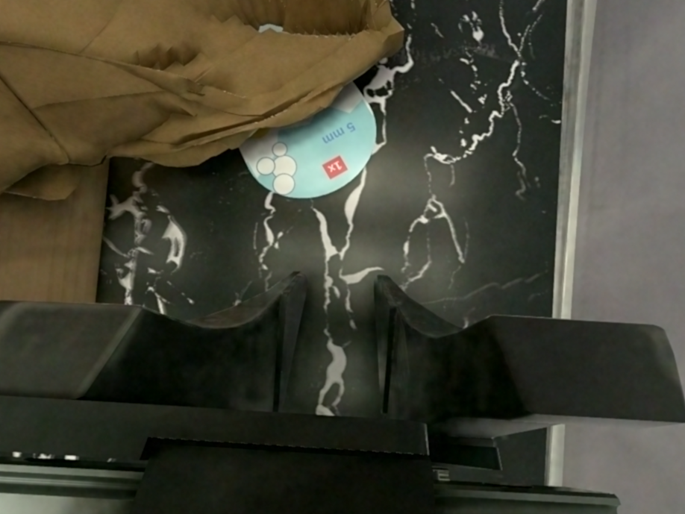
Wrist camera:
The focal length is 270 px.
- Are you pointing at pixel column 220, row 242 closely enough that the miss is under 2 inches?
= no
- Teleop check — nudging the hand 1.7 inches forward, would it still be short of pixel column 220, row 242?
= no
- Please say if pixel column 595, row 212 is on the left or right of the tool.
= right
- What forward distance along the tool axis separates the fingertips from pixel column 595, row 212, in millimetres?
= 45
